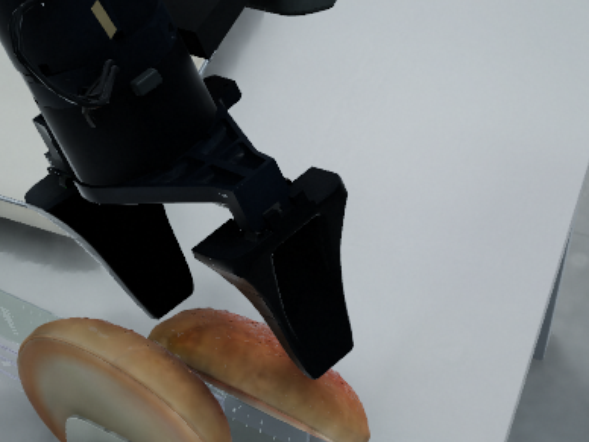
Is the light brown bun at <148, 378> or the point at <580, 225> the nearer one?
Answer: Closer: the light brown bun at <148, 378>
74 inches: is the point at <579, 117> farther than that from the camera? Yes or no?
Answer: no
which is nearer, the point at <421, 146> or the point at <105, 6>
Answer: The point at <105, 6>, by the look of it.
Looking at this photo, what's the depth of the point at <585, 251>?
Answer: Its depth is about 77 inches.
